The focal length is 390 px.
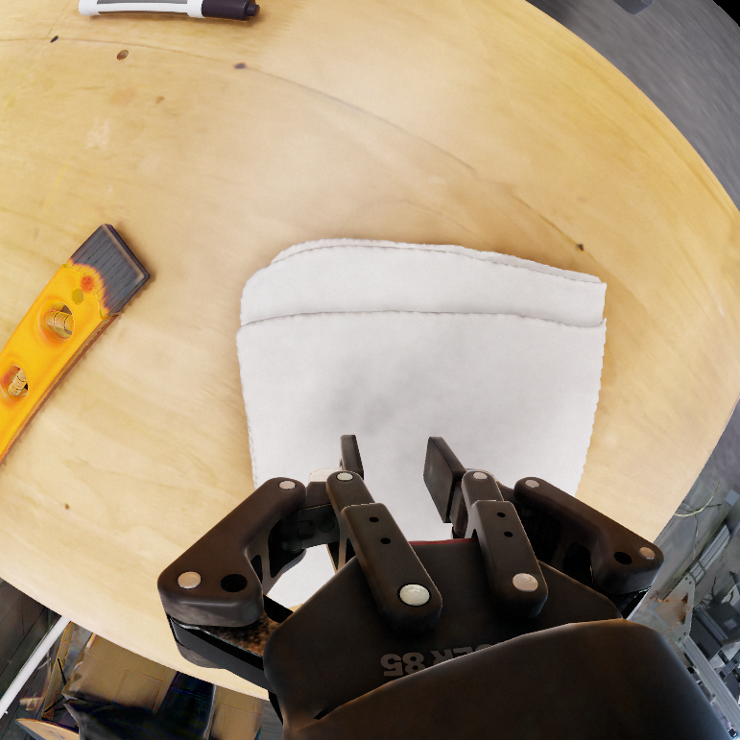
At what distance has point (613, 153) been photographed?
0.625ft

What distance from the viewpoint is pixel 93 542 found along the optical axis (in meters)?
0.215

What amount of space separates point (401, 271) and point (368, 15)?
15.5 centimetres

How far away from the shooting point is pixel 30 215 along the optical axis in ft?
0.530

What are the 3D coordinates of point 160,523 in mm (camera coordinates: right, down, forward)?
(-136, 99, 217)

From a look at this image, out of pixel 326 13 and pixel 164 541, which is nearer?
pixel 326 13

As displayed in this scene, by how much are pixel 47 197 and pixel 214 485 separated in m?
0.207

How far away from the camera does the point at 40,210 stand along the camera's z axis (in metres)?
0.162

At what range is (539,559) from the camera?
116 mm

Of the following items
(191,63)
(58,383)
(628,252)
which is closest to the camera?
(191,63)

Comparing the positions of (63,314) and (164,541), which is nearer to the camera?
(63,314)

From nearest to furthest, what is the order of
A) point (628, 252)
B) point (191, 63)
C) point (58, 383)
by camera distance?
point (191, 63) < point (58, 383) < point (628, 252)

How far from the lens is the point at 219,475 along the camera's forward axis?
0.213m

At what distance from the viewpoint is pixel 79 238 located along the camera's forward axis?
171 mm

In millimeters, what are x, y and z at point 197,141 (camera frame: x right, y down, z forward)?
(-85, -123, 169)

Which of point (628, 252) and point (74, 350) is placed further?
point (628, 252)

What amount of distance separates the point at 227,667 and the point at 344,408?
0.141 meters

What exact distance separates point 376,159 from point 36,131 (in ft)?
0.687

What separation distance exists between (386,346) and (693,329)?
0.237 metres

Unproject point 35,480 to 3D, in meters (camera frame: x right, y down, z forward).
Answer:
(-0.238, 0.072, 0.199)

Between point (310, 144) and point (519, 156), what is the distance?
11.2 cm

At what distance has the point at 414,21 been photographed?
6.41 inches

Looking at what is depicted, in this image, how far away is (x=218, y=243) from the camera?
0.602ft
